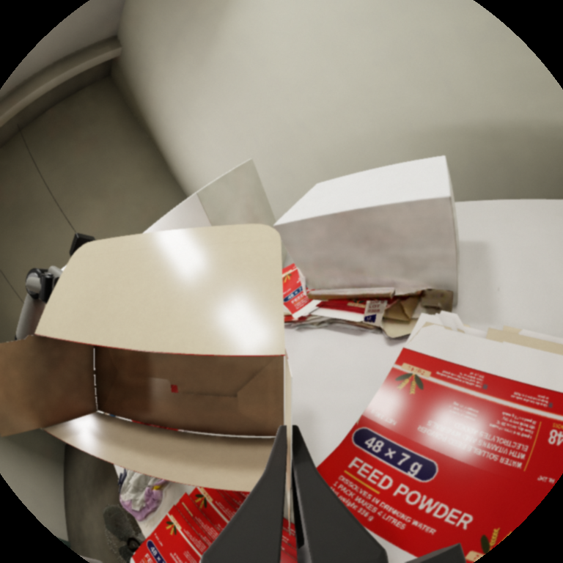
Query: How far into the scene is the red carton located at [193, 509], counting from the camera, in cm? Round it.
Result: That's 23 cm.
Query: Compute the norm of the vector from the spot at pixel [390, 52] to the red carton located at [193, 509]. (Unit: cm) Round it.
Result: ~147 cm
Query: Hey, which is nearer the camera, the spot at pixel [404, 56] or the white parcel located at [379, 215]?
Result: It's the white parcel located at [379, 215].
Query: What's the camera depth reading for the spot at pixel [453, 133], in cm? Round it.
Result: The depth is 66 cm.
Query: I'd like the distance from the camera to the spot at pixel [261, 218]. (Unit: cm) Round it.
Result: I'd estimate 62 cm.
